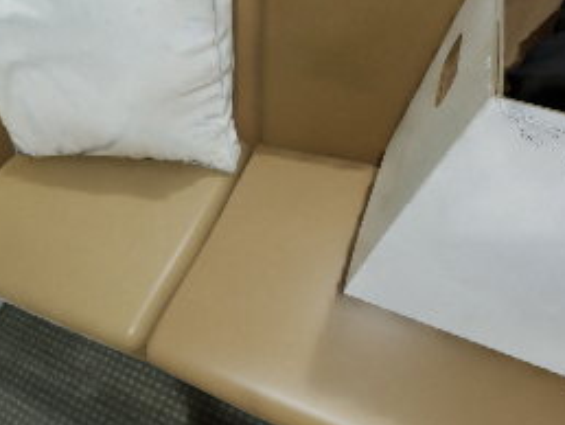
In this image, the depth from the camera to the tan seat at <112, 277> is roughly 20.1 inches.
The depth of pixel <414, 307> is 17.0 inches.
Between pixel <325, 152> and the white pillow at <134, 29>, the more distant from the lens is pixel <325, 152>.
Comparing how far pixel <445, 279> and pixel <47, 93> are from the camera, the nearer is pixel <445, 279>.
